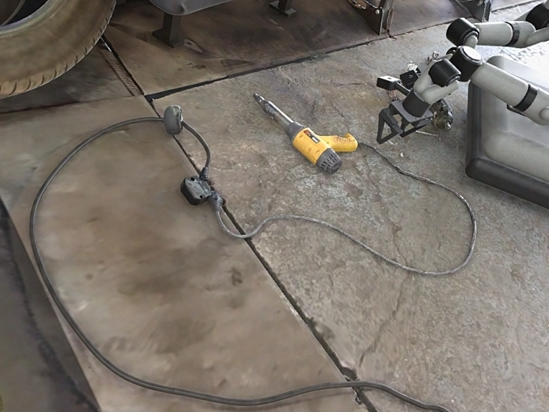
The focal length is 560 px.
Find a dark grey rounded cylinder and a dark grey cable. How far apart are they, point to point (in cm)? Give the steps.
Dark grey rounded cylinder: at (172, 112), depth ≈ 124.4 cm
Dark grey cable: at (32, 232), depth ≈ 98.4 cm
Difference in the image plane ≈ 30.3 cm
Depth difference = 124.4 − 98.4 = 26.0 cm
Total distance = √(difference in the image plane² + depth difference²) = √(30.3² + 26.0²) = 39.9 cm
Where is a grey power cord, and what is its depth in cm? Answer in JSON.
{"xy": [380, 256], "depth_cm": 122.0}
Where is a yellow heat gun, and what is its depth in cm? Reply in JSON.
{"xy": [318, 156], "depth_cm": 134.3}
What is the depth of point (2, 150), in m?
1.105
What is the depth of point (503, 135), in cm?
136.6
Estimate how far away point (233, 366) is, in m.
0.940
